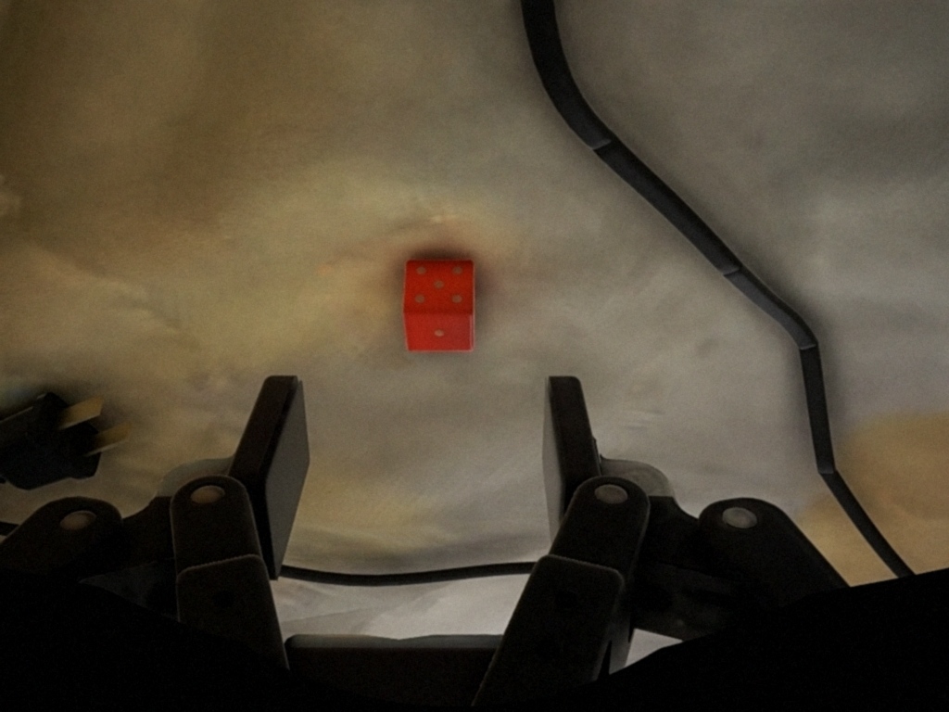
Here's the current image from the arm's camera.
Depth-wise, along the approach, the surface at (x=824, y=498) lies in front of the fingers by 80 millimetres.
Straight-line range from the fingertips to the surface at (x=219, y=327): 74 millimetres.
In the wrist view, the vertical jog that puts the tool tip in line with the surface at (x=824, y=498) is 81 millimetres down.
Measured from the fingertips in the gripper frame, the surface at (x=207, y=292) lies 54 millimetres to the left, 9 millimetres up and 41 millimetres forward.
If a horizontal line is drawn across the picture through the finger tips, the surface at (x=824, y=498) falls below it.
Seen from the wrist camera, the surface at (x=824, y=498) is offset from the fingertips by 122 millimetres to the right.
